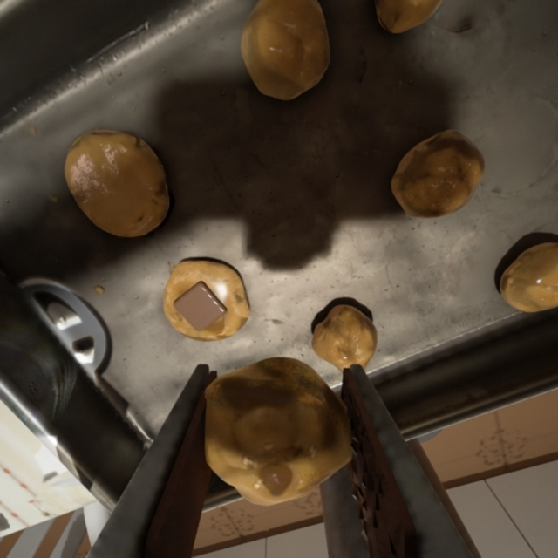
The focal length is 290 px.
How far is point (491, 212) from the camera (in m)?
0.19
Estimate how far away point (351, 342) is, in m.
0.18
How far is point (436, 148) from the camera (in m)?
0.15
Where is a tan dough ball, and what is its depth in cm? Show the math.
Location: (341, 339)
Edges: (322, 322), (372, 356)
Size in the image = √((372 - 322)² + (356 - 322)²) = 60 px
Real size ≈ 3.8 cm
Depth = focal length × real size / size in the image = 290 × 3.8 / 60 = 18.4 cm
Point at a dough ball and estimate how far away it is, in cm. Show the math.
Location: (277, 55)
Edges: (241, 50), (329, 50)
Size in the image = 329 - 241 = 88 px
Real size ≈ 4.4 cm
Depth = focal length × real size / size in the image = 290 × 4.4 / 88 = 14.5 cm
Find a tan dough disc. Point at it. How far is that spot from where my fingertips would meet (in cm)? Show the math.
Where the fingertips would meet: at (279, 400), depth ≈ 9.7 cm
Tan dough disc: at (216, 287), depth ≈ 19.6 cm
Ahead = object depth - fingertip depth = 19.6 - 9.7 = 9.9 cm
Right of the fingertips ≈ -4.2 cm
Down from the fingertips ≈ -3.5 cm
Straight-line distance = √(ahead² + right² + down²) = √(9.9² + (-4.2)² + (-3.5)²) = 11.3 cm
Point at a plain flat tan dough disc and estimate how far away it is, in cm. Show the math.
Location: (135, 191)
Edges: (76, 203), (160, 161)
Size in the image = √((160 - 76)² + (203 - 161)²) = 94 px
Real size ≈ 6.0 cm
Depth = focal length × real size / size in the image = 290 × 6.0 / 94 = 18.5 cm
